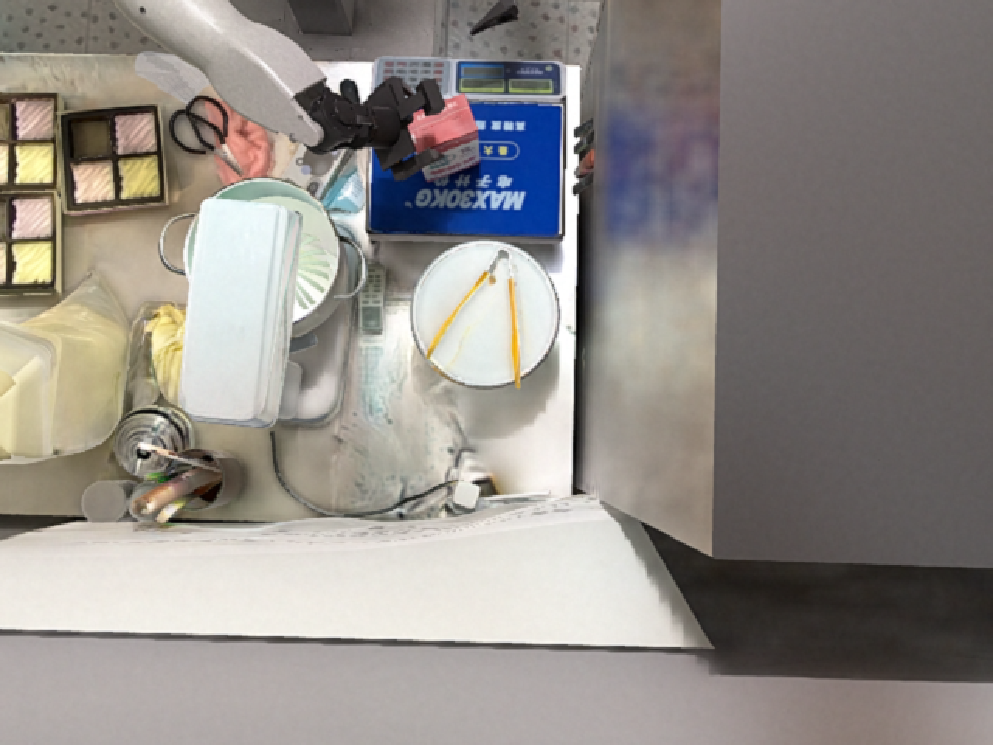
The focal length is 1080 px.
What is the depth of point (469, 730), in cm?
58.7
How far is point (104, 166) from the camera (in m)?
1.878
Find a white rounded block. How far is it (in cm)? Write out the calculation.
Pixel: (238, 322)
Endpoints: (258, 428), (282, 206)
Apparent size = sqrt((282 - 258)**2 + (428 - 206)**2) = 223 px
Actual size ~ 31.0 cm
Depth = focal length * actual size / apparent size = 1080 * 31.0 / 223 = 150.1 cm
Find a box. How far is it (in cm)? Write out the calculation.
Pixel: (140, 146)
Endpoints: (57, 164), (164, 154)
Apparent size = sqrt((164 - 57)**2 + (164 - 154)**2) = 107 px
Actual size ~ 18.5 cm
Depth = focal length * actual size / apparent size = 1080 * 18.5 / 107 = 186.7 cm
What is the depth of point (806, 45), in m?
0.727
